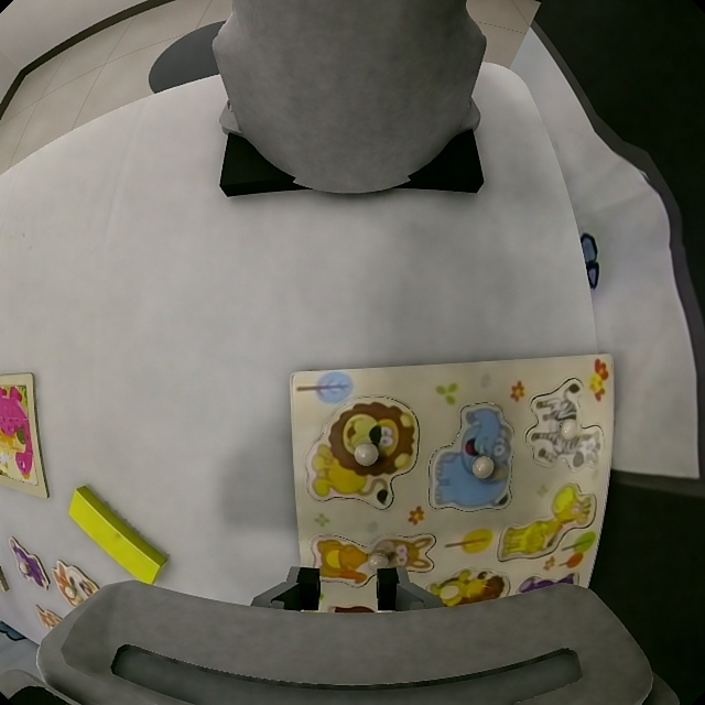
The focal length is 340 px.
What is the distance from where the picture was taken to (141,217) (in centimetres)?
20.4

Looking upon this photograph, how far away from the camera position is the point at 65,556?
18.7 cm

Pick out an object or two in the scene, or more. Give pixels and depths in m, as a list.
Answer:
- wooden animal peg puzzle board [520, 541]: 0.187 m
- yellow block [127, 553]: 0.175 m
- wooden dinosaur puzzle board [14, 484]: 0.186 m

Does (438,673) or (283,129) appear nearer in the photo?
(438,673)

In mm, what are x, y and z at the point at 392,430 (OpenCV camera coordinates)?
(23, 44, 189)

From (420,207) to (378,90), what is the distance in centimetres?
9.3

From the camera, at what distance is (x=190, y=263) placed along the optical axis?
0.201m

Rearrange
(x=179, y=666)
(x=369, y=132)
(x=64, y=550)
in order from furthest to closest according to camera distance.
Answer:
(x=64, y=550)
(x=369, y=132)
(x=179, y=666)

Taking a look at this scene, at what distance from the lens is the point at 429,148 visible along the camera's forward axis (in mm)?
175

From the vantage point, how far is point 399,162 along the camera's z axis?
174 millimetres

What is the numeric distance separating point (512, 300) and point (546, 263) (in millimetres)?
41

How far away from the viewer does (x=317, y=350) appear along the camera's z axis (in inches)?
7.80

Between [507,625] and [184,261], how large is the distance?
0.845 ft

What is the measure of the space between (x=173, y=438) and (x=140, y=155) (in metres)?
0.228

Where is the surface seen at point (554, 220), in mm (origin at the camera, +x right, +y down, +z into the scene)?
(147, -96, 202)

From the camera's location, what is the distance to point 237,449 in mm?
194

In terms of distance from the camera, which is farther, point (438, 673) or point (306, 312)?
point (306, 312)

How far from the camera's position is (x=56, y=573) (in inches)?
7.14
